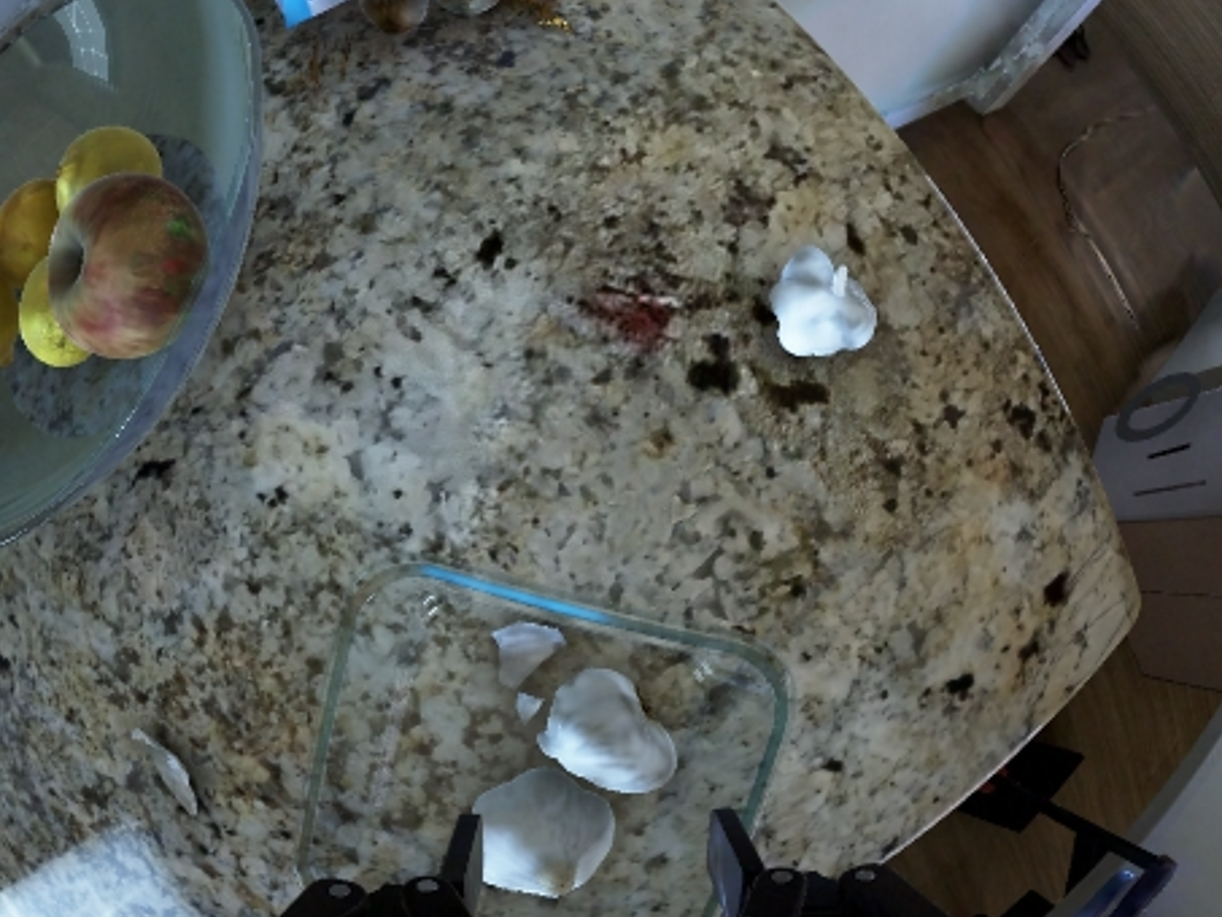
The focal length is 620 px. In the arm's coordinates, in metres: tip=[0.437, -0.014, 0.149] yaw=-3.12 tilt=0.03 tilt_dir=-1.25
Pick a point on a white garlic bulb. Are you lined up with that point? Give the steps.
White garlic bulb: pixel (810, 292)
Spot straight below the gripper: (591, 768)
Offset right in the image: about 0.091 m
Offset up in the image: about 0.185 m
Image right, in the arm's axes = (cos(yaw), sin(yaw)) = (cos(-3.12), sin(-3.12)) = (-1.000, -0.022)
Image up, in the arm's axes = (-sin(yaw), cos(yaw)) = (0.022, -1.000)
Move = offset right * image right + offset up * image up = 0.091 * (-1.000, -0.022) + 0.185 * (0.022, -1.000) = (-0.087, -0.187) m
New position = tip + move = (0.437, -0.014) + (-0.087, -0.187) = (0.350, -0.201) m
Distance to move = sqrt((-0.087)^2 + (-0.187)^2) = 0.206 m
Lined up (within 0.02 m)? 0.206 >= 0.02, so no
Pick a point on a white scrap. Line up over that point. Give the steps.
White scrap: pixel (168, 770)
Spot straight below the gripper: (591, 768)
Offset right in the image: about -0.216 m
Offset up in the image: about -0.045 m
Image right, in the arm's axes = (cos(yaw), sin(yaw)) = (cos(-3.12), sin(-3.12)) = (-1.000, -0.022)
Image up, in the arm's axes = (-sin(yaw), cos(yaw)) = (0.022, -1.000)
Move = offset right * image right + offset up * image up = -0.216 * (-1.000, -0.022) + (-0.045) * (0.022, -1.000) = (0.215, 0.050) m
New position = tip + move = (0.437, -0.014) + (0.215, 0.050) = (0.652, 0.036) m
Distance to move = sqrt(0.215^2 + 0.050^2) = 0.221 m
Lined up to begin with (within 0.02 m)? 0.221 >= 0.02, so no
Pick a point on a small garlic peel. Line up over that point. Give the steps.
Small garlic peel: pixel (543, 643)
Spot straight below the gripper: (591, 768)
Offset right in the image: about -0.019 m
Offset up in the image: about 0.042 m
Image right, in the arm's axes = (cos(yaw), sin(yaw)) = (cos(-3.12), sin(-3.12)) = (-1.000, -0.022)
Image up, in the arm's axes = (-sin(yaw), cos(yaw)) = (0.022, -1.000)
Move = offset right * image right + offset up * image up = -0.019 * (-1.000, -0.022) + 0.042 * (0.022, -1.000) = (0.020, -0.042) m
New position = tip + move = (0.437, -0.014) + (0.020, -0.042) = (0.457, -0.056) m
Distance to move = sqrt(0.020^2 + (-0.042)^2) = 0.047 m
Lined up to begin with (within 0.02 m)? 0.047 >= 0.02, so no
